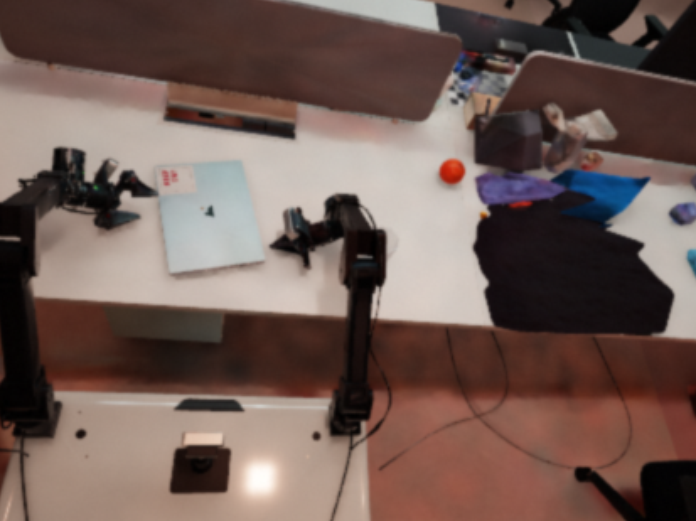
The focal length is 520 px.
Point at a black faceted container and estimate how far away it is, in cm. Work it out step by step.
Position in the image: (503, 135)
Opposite edges: (473, 134), (542, 134)
Size in pixels = 542 - 473 = 69 px
Real size ≈ 20.7 cm
Distance = focal length × real size / size in pixels = 520 × 20.7 / 69 = 156.0 cm
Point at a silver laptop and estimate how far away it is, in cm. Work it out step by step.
Position in the image: (194, 201)
Opposite edges: (161, 221), (252, 209)
Size in pixels = √((252 - 161)² + (221 - 209)²) = 92 px
Real size ≈ 22.2 cm
Distance = focal length × real size / size in pixels = 520 × 22.2 / 92 = 125.5 cm
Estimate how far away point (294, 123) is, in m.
1.585
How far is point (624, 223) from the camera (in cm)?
171.1
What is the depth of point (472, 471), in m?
1.936
